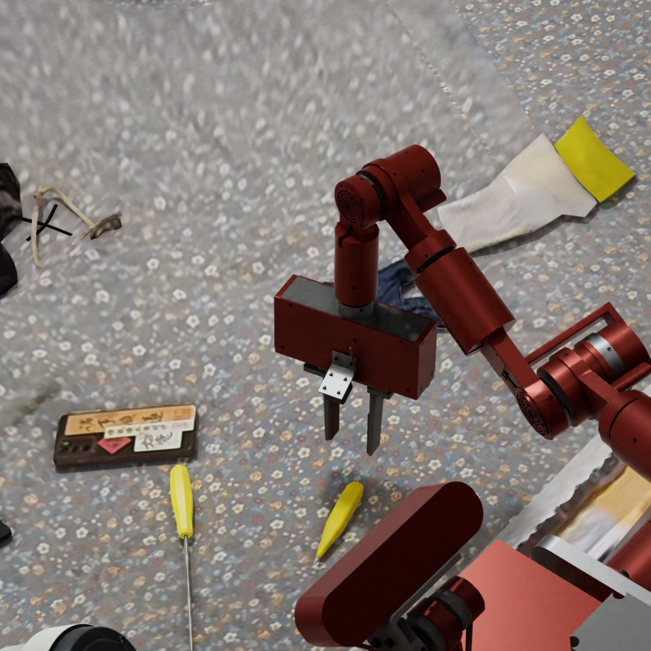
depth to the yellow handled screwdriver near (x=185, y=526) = 2.50m
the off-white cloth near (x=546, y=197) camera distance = 2.77m
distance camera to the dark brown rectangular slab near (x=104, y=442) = 2.61m
